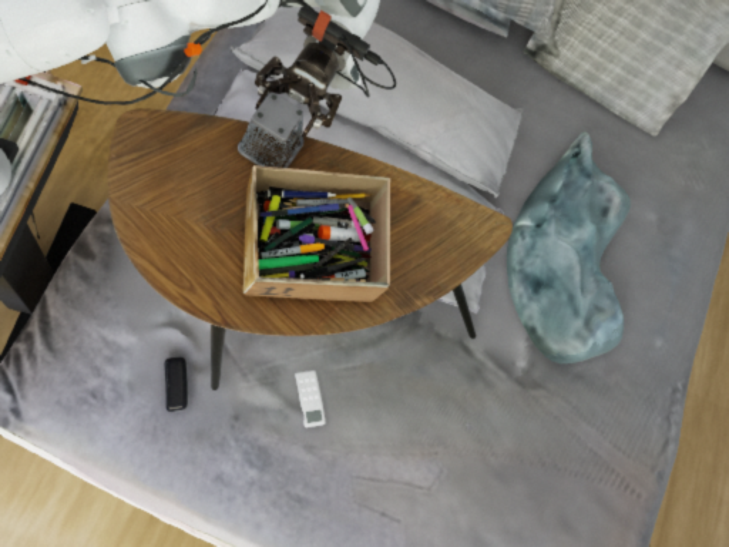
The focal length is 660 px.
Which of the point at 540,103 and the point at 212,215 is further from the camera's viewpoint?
the point at 540,103

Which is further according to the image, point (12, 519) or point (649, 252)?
point (649, 252)

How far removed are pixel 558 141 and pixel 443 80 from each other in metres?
0.480

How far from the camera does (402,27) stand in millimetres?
2030

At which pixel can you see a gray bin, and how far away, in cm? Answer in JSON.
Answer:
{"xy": [275, 110], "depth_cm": 113.8}

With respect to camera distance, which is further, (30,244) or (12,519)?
(12,519)

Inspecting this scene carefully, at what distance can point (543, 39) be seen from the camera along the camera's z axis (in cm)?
206.2

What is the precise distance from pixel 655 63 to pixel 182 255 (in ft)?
5.276

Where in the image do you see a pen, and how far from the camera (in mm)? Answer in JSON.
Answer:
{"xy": [332, 208], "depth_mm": 1156}

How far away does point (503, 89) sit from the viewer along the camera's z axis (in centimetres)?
205.8

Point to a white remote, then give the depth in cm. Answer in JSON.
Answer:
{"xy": [312, 410], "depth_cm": 160.5}

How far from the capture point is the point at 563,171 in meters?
1.945

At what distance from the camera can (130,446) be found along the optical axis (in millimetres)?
1501

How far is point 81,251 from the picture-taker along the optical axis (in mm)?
1615

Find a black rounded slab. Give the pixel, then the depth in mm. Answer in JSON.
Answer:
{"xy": [172, 393], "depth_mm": 1517}

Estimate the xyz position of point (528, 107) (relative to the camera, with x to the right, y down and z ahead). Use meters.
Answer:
(0.511, -0.515, 2.062)

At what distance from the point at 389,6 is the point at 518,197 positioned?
0.713 metres

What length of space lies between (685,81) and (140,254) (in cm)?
174.4

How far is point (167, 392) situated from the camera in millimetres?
1518

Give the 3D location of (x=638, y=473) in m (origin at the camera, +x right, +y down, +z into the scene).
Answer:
(0.739, 0.539, 1.790)

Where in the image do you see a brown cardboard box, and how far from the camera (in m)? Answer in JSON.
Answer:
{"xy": [379, 191], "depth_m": 1.202}

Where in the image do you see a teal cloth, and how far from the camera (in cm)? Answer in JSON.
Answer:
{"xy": [554, 251], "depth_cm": 183.1}

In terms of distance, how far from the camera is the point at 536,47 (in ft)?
6.840
